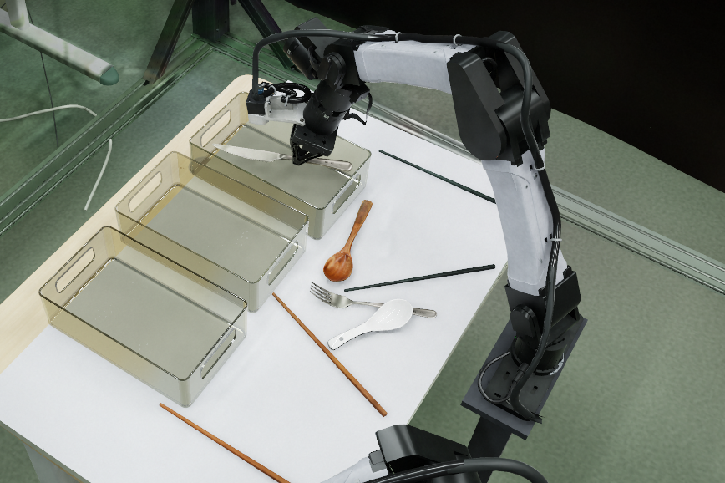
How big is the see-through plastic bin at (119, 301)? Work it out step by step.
Real size ≈ 27.3 cm
Edges: (66, 262), (226, 361)
Apparent size = √((226 − 66)² + (361 − 262)²) = 188 px
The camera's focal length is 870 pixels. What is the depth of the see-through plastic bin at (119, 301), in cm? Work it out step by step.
Distance from the camera = focal length × real size ÷ apparent size = 870 × 27.3 ÷ 188 = 126.3 cm
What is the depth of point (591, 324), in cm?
201.7
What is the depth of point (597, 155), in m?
2.347
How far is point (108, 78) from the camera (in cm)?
252.8
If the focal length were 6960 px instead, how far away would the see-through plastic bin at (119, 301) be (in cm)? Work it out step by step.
Distance from the camera = focal length × real size ÷ apparent size = 6960 × 27.3 ÷ 188 = 1010.7 cm
